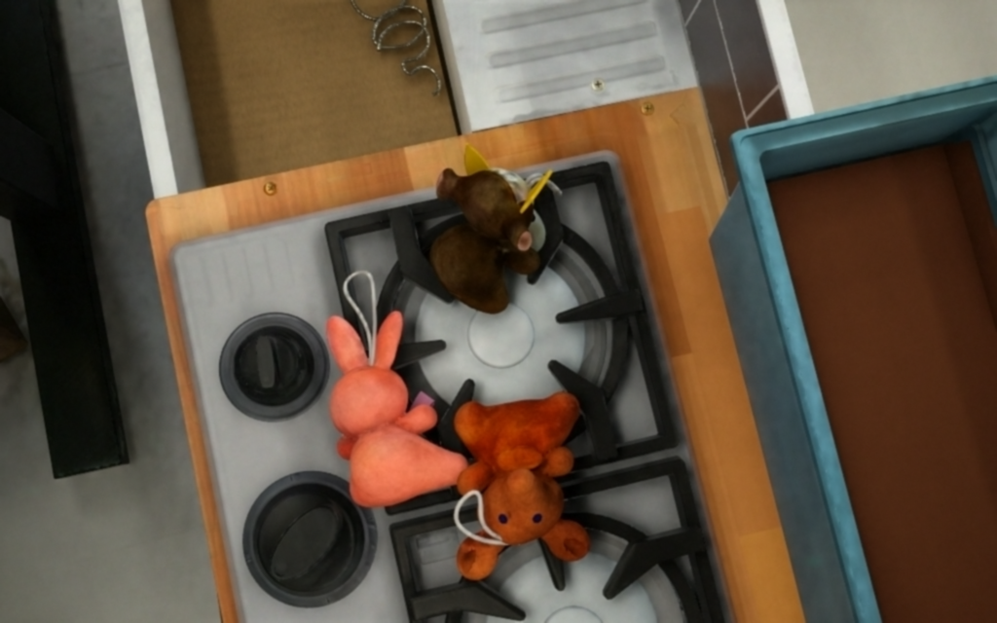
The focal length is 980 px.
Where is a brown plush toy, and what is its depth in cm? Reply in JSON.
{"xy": [475, 281], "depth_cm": 42.1}
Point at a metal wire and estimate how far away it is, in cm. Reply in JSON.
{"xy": [403, 62], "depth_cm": 58.2}
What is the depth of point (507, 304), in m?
0.441
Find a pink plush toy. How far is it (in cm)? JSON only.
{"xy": [381, 447], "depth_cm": 40.2}
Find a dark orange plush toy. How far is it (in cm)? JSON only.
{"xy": [539, 428], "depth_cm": 40.6}
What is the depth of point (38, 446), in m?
1.011
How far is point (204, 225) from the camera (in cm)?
47.4
